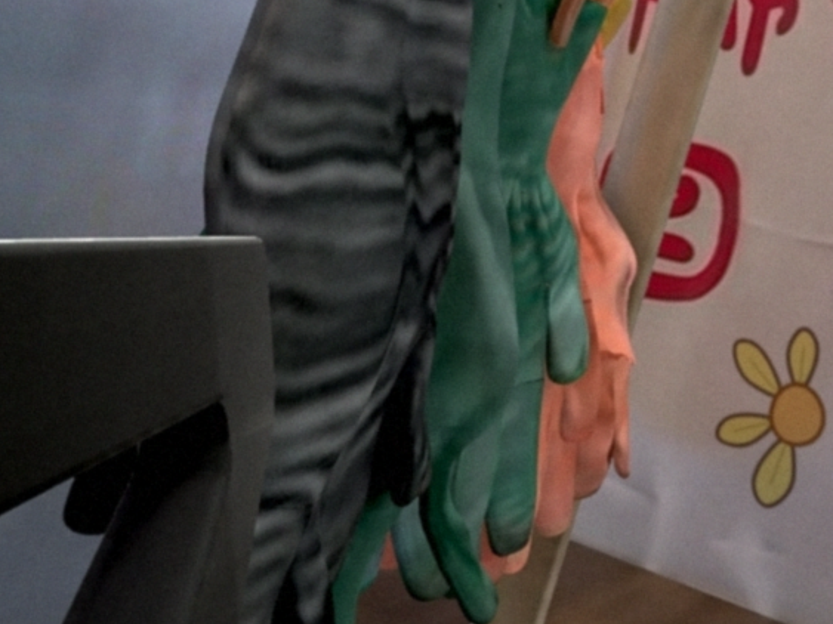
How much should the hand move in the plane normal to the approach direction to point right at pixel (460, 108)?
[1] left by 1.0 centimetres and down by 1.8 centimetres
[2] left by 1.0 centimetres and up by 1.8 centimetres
1
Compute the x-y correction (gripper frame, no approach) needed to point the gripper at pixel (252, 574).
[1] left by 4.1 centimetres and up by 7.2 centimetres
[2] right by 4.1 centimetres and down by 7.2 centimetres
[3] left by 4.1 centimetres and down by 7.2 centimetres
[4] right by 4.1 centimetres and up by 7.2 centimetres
3
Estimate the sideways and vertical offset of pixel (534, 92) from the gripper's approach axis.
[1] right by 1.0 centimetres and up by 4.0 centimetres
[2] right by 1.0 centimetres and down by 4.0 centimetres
2
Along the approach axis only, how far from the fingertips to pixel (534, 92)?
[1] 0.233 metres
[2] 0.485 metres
1
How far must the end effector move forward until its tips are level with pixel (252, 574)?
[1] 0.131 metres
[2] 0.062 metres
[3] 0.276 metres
2
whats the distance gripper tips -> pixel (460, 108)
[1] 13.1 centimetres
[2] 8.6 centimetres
1
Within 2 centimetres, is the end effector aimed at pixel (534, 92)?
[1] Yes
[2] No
2
